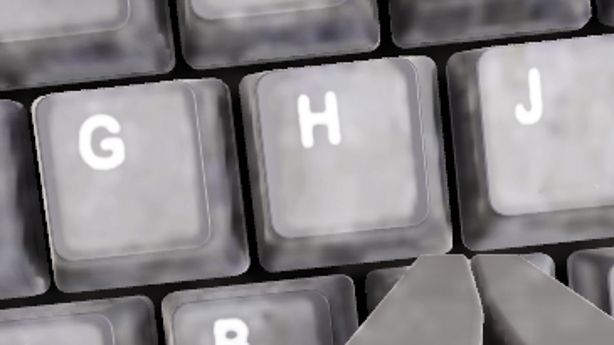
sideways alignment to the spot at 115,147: 3.0 cm to the left
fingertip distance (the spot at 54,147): 3.8 cm
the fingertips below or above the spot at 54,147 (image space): below
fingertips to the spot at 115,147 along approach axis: 0.7 cm
